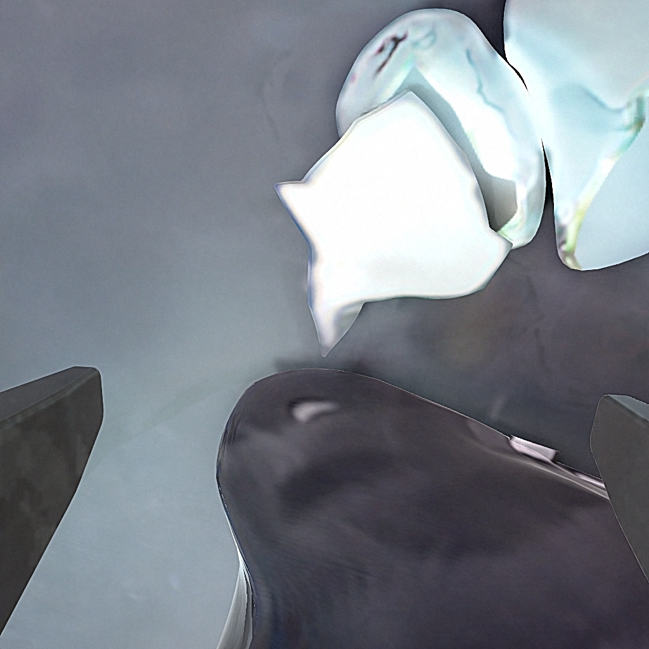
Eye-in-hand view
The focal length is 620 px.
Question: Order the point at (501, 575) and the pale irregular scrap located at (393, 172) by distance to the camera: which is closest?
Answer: the point at (501, 575)

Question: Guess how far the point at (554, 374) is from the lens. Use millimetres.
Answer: around 215 mm

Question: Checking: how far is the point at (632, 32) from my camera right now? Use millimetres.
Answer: around 168 mm

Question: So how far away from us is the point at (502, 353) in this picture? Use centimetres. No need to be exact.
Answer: around 22 cm

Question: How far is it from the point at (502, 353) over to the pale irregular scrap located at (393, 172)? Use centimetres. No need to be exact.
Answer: around 8 cm

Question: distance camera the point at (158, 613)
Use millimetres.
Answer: around 297 mm

